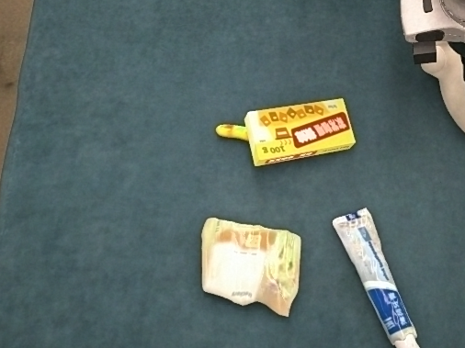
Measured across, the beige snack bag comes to 131mm.
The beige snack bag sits 916mm from the camera.
